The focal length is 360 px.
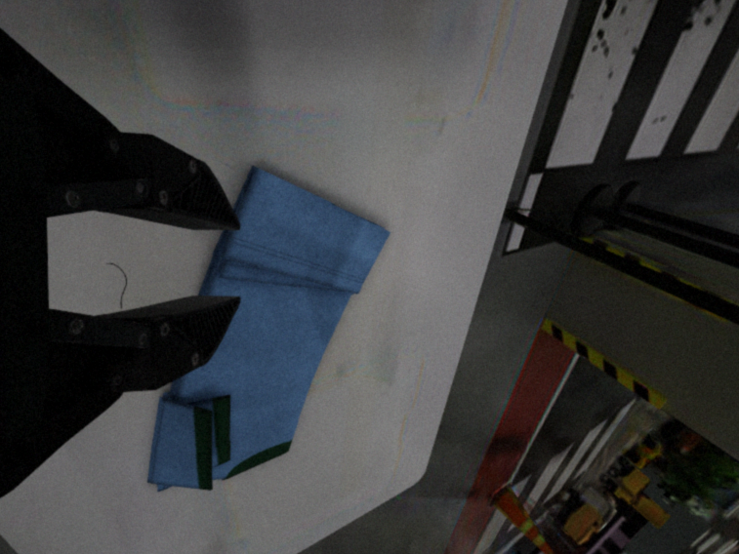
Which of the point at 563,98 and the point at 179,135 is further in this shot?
the point at 563,98

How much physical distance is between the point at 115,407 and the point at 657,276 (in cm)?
153.3

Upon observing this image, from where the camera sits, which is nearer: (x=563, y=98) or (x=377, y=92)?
(x=377, y=92)

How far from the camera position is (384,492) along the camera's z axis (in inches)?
29.44

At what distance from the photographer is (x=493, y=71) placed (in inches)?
14.39

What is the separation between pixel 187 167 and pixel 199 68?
15.0 centimetres

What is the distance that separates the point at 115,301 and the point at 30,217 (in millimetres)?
268

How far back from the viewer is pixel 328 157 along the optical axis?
12.59 inches

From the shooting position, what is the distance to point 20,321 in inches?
2.47

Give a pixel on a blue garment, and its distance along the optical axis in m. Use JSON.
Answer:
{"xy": [296, 237], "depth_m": 0.320}

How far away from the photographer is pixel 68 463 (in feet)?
1.108

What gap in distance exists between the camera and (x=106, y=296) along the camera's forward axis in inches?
11.12

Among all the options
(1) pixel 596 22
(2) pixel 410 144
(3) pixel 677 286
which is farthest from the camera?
(1) pixel 596 22

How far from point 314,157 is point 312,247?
0.262ft

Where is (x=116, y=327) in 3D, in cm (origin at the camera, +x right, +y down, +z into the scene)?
(-7.2, 1.4, 10.1)

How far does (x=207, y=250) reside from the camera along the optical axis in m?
0.305

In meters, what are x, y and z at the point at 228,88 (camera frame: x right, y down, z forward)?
(-0.101, -0.135, 0.256)

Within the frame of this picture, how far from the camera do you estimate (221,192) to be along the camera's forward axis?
164mm
